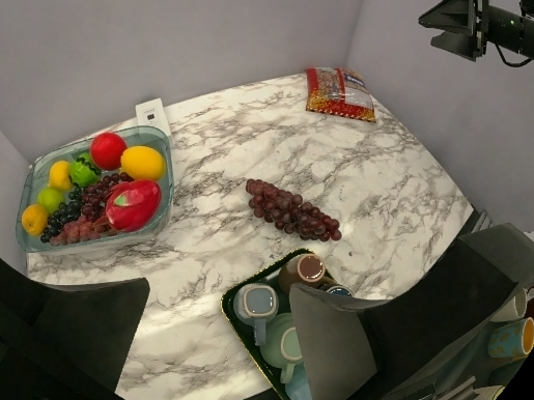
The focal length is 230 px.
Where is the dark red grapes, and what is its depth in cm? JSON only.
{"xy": [316, 224], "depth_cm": 38.1}
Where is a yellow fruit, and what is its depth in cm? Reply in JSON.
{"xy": [150, 158], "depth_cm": 40.3}
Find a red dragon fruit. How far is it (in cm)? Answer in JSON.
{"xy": [130, 196], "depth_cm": 35.0}
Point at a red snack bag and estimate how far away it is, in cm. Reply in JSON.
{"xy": [331, 93], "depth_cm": 61.2}
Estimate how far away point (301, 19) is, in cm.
59.0
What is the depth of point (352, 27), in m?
0.67
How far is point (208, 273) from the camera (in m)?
0.38
